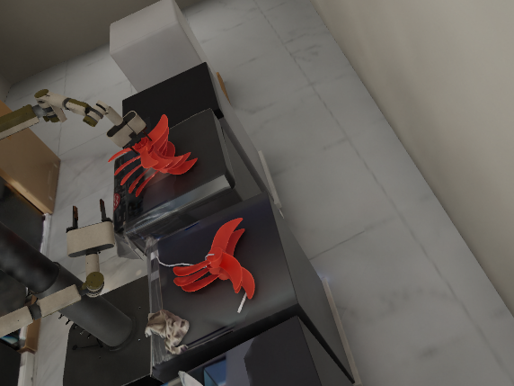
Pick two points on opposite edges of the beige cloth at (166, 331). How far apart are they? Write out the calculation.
True size ≈ 14.5 cm
Edge pixels: (166, 349), (167, 310)
Apparent size = √((167 - 166)² + (349 - 310)²) = 39 px
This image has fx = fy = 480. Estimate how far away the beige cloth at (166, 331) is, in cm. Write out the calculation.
Distance = focal length × true size / apparent size = 480 × 14.5 / 39 = 178.5 cm
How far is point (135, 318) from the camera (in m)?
2.51
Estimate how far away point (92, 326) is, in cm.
227.3
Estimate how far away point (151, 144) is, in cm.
218.5
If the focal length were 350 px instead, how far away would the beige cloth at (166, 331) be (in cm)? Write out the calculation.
Distance = focal length × true size / apparent size = 350 × 14.5 / 39 = 130.1 cm
